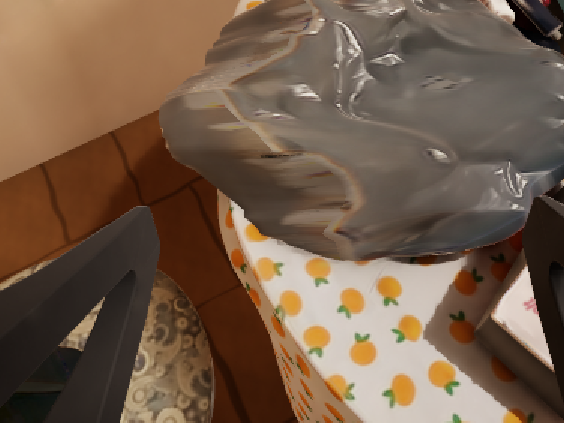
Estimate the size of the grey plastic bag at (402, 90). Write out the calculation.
Actual size ≈ 27.0 cm
Endpoints: (279, 239), (478, 1)
Size in pixels = √((478 − 279)² + (239 − 1)²) = 310 px
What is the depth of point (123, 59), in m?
1.260
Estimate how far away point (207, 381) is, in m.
0.642
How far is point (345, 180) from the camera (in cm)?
32.1
